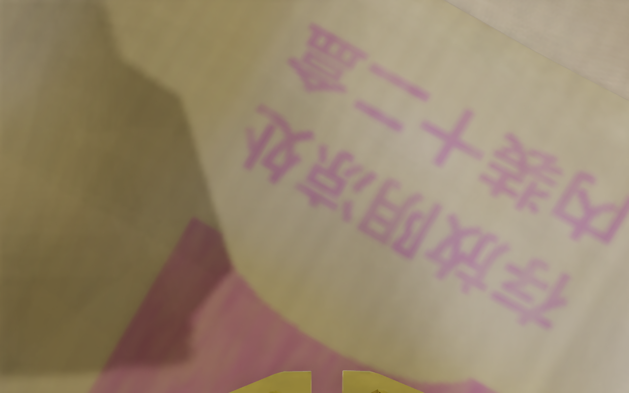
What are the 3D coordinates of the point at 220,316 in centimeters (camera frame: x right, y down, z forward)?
(-2.2, 2.8, 15.2)

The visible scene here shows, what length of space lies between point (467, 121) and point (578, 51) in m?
0.034

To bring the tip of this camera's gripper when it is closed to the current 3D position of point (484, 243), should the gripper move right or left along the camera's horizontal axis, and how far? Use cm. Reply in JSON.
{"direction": "right", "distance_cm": 3.8}

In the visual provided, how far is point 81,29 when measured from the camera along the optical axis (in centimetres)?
16.0

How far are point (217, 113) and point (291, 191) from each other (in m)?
0.026

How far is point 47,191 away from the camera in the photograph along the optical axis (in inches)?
6.16

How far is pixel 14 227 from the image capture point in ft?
0.509

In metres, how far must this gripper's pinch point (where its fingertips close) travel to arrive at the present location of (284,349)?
0.059

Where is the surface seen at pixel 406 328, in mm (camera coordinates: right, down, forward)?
(21, 31, 150)

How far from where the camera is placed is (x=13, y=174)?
157 mm

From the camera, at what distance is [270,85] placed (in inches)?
6.15

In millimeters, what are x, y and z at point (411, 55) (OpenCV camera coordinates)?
(23, -34, 154)

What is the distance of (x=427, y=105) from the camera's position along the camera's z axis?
0.153 m

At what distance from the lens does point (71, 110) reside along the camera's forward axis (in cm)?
15.8

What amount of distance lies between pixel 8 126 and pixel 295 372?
0.361 ft

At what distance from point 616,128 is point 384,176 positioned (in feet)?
0.184

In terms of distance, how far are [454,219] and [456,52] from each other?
4.0 centimetres

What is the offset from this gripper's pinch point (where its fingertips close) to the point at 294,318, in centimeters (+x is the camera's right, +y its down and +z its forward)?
(-0.6, 0.1, 5.9)

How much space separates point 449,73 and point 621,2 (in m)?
0.048

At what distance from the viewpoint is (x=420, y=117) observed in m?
0.153

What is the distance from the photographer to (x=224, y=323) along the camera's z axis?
151mm
